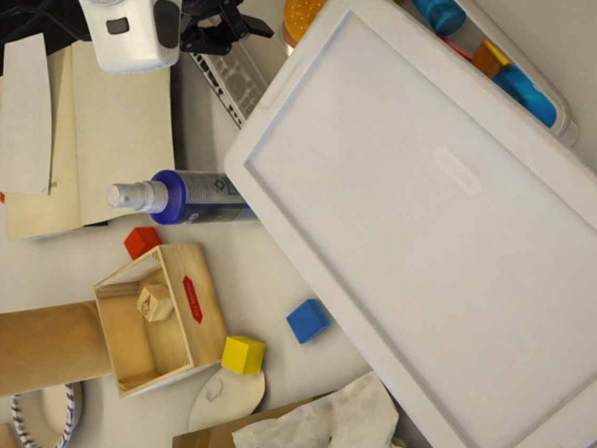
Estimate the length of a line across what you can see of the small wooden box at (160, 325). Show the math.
Real span ≈ 13.8 cm
Endpoints: (139, 257), (178, 380)
Span in pixels = sqrt((178 - 139)^2 + (380 - 257)^2) = 129 px
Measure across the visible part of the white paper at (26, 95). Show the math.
Real span ≈ 21.8 cm
Endpoints: (22, 193), (30, 36)
Span in pixels = sqrt((30 - 22)^2 + (193 - 36)^2) = 157 px
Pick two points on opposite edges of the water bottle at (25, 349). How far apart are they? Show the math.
Real span ≈ 8.9 cm
Endpoints: (17, 311), (34, 390)
Span in pixels = sqrt((34 - 17)^2 + (390 - 311)^2) = 81 px
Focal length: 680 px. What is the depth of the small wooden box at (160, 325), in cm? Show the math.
Depth = focal length * real span / span in pixels = 680 * 13.8 / 129 = 72.7 cm
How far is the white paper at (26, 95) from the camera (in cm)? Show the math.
Depth = focal length * real span / span in pixels = 680 * 21.8 / 157 = 94.4 cm
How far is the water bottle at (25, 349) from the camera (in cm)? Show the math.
Depth = focal length * real span / span in pixels = 680 * 8.9 / 81 = 74.7 cm
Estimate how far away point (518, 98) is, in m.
0.517
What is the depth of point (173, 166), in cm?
75.8
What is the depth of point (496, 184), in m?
0.439
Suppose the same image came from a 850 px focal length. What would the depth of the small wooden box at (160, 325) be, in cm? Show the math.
Depth = focal length * real span / span in pixels = 850 * 13.8 / 129 = 90.9 cm
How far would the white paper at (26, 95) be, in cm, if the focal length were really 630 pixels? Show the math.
Depth = focal length * real span / span in pixels = 630 * 21.8 / 157 = 87.5 cm
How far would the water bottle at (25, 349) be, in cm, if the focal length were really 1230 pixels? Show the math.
Depth = focal length * real span / span in pixels = 1230 * 8.9 / 81 = 135.1 cm
